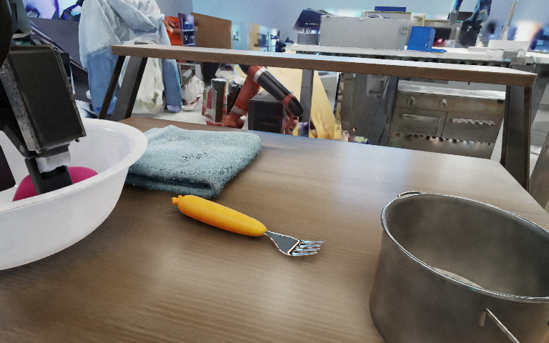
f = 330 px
Question: Quick one: depth of the fork at x=199, y=207?
Answer: 0.288 m

Question: Find the real distance, not the image one, between the light blue towel at x=194, y=154 and the fork at x=199, y=207.
Answer: 0.113 m

Question: Estimate how far from the lens the spot at x=355, y=212 is.
Answer: 0.325 m

Question: Find which of the spot at x=276, y=118 and the spot at x=480, y=256 lies farther from the camera.
Answer: the spot at x=276, y=118

